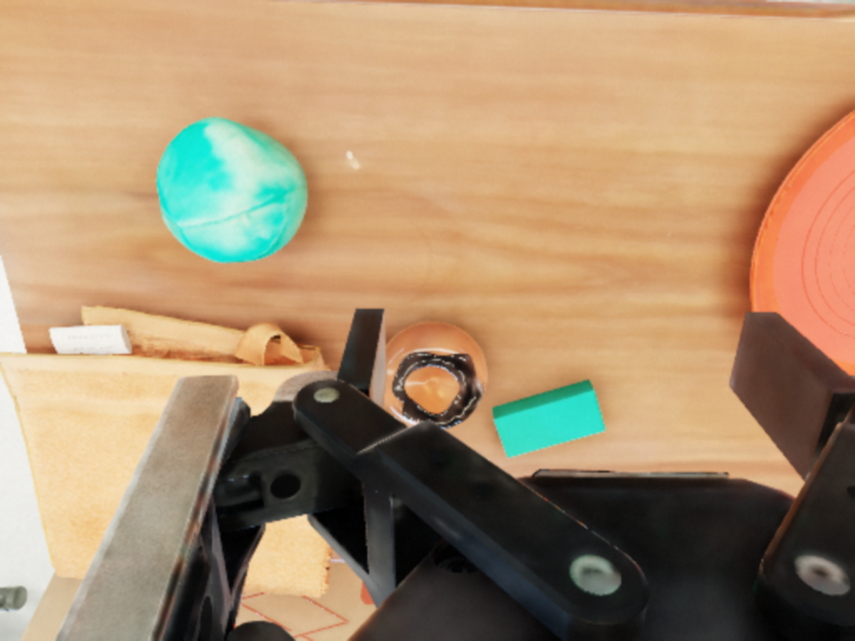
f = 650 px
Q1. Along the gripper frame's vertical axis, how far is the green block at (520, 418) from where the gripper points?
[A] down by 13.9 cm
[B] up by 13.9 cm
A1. A

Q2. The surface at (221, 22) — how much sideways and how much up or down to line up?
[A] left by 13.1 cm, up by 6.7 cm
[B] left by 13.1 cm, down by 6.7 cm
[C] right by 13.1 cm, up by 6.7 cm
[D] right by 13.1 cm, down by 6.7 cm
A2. A

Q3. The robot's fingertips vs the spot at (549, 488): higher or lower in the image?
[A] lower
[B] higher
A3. B

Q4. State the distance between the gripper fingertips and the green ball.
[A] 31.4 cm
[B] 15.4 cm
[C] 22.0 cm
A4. B

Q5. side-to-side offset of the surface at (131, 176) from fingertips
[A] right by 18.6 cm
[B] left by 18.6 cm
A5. B

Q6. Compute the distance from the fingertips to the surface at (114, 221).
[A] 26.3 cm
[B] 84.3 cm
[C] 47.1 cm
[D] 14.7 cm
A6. A

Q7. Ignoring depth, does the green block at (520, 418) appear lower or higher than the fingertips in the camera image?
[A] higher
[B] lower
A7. B

